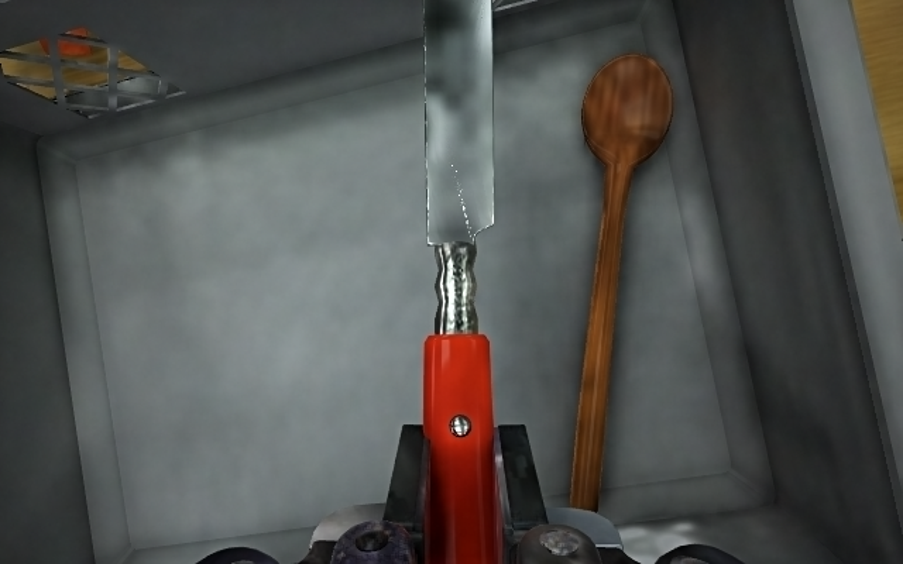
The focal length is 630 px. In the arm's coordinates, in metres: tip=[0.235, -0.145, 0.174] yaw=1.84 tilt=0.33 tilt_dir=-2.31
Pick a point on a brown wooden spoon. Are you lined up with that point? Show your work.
Brown wooden spoon: pixel (622, 141)
Going straight down, the gripper lands at: (519, 374)
Error right in the picture ≈ 0.050 m
Error up in the picture ≈ 0.114 m
Picture right, in the arm's axes = (cos(yaw), sin(yaw)) = (cos(1.84), sin(1.84)) = (-0.266, 0.964)
Picture up, in the arm's axes = (-sin(yaw), cos(yaw)) = (-0.964, -0.266)
Move = error right × picture right + error up × picture up = 0.050 × (-0.266, 0.964) + 0.114 × (-0.964, -0.266) = (-0.123, 0.018) m
New position = tip + move = (0.235, -0.145) + (-0.123, 0.018) = (0.112, -0.127) m
Length of the move = √((-0.123)² + 0.018²) = 0.124 m
Lined up (within 0.02 m)? 0.124 ≥ 0.02, so no
